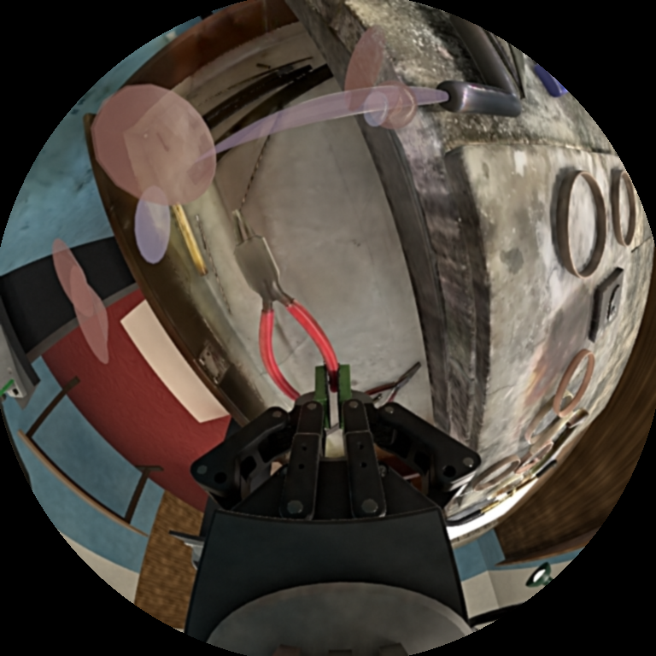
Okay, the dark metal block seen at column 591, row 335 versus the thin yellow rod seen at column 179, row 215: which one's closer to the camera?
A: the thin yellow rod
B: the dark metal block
B
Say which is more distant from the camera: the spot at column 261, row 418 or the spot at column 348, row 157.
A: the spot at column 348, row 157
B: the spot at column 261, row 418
A
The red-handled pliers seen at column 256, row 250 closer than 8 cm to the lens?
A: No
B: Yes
A
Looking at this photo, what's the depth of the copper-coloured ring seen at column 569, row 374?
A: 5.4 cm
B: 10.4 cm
B
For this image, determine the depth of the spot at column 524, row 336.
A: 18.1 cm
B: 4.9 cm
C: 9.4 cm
C
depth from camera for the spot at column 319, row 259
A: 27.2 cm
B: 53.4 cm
A
